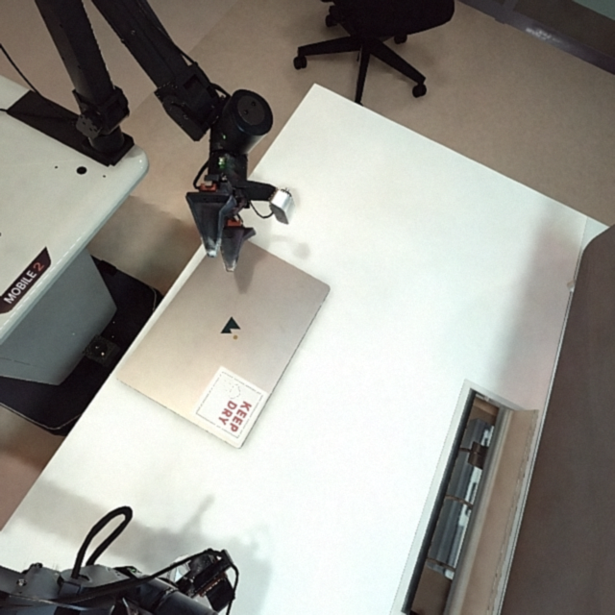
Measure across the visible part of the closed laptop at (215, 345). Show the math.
Real size ≈ 32.1 cm
Edges: (177, 414), (268, 251)
Size in pixels = √((268 - 177)² + (414 - 251)²) = 187 px
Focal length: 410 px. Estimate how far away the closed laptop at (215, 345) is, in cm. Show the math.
Distance from the camera = focal length · real size / size in pixels = 410 · 32.1 / 187 = 70.4 cm
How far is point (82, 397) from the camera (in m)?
1.210
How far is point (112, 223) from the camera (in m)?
1.572
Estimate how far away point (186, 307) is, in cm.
69.6
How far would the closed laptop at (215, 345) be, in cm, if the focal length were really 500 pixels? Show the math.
Distance from the camera = focal length · real size / size in pixels = 500 · 32.1 / 187 = 85.8 cm
